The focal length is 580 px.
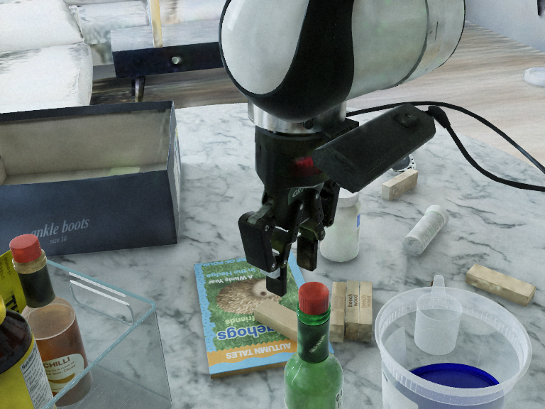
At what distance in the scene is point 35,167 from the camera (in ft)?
3.327

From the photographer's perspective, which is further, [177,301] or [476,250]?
[476,250]

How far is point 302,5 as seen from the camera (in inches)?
12.41

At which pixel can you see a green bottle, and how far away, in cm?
(304, 369), 46.0 cm

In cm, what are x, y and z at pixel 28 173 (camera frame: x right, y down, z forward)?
(-42.6, -5.4, 101.8)

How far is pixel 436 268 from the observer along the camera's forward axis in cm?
75.0

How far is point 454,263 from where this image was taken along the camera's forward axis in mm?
757

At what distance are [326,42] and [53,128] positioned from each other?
2.561 feet

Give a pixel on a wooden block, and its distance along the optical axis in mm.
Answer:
[523,292], 677 mm

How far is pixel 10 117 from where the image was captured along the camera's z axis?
0.968 metres

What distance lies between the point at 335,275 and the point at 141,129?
0.459m

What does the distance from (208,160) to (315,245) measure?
1.591 feet

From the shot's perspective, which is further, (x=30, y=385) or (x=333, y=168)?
(x=30, y=385)

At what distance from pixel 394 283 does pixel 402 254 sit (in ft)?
0.215

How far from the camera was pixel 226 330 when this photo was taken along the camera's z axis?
649 mm

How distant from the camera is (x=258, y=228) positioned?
0.508 meters

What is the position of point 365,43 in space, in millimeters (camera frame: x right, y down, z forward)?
(54, -94, 341)

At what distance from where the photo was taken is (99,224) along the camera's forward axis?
0.784 meters

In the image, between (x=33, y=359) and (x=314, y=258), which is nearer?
(x=33, y=359)
